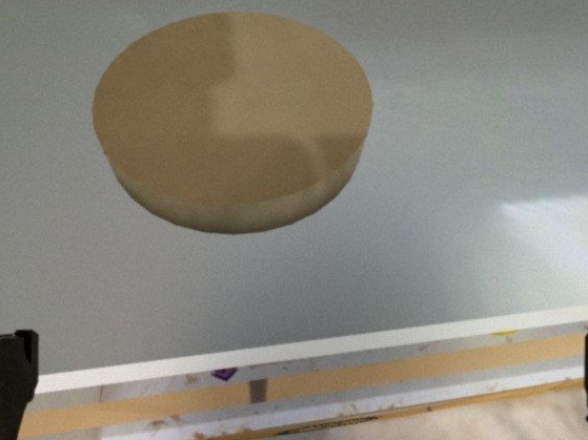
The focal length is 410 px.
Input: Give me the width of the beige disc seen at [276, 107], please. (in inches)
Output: 3.7in.
